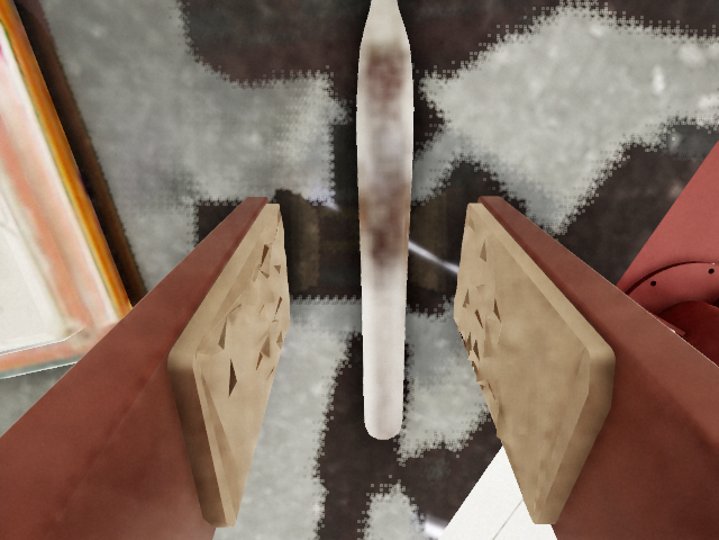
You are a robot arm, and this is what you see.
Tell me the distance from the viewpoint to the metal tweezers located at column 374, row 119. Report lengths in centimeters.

about 6.4 centimeters

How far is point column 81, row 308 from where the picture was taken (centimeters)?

about 7.4 centimeters

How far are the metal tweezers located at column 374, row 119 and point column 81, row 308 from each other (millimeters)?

about 63 millimeters

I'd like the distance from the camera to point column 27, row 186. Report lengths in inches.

about 2.7 inches

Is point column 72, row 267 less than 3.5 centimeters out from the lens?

no

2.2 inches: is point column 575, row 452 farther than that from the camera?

no

